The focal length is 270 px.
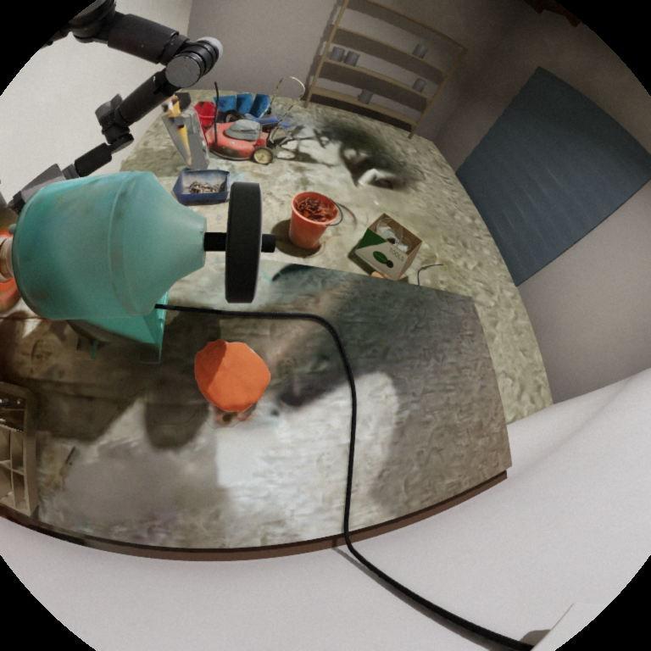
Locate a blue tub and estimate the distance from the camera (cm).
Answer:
[180,183], 163.5 cm

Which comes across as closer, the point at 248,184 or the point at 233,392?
the point at 248,184

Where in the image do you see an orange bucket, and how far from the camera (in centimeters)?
(308, 233), 164.6 centimeters

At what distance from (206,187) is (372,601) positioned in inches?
88.37

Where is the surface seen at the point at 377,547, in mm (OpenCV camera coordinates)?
(82, 348, 327)

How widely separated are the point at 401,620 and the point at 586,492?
359 mm

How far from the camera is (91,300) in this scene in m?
0.211

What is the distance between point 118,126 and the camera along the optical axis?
359mm

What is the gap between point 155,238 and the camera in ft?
0.759

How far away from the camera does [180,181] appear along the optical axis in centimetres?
161.6

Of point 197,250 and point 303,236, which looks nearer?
point 197,250

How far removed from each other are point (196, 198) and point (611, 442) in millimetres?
2337

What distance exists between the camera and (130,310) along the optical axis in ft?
0.816

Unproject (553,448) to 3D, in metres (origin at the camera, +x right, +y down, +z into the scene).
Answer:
(0.700, 0.379, 0.578)

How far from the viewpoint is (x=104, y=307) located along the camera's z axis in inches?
8.90

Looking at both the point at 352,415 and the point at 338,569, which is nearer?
the point at 338,569

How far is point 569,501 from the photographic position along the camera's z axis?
0.793ft

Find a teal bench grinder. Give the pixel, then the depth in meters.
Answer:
[136,245], 0.214 meters

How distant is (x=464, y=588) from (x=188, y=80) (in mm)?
829

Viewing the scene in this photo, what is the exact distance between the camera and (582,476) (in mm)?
295
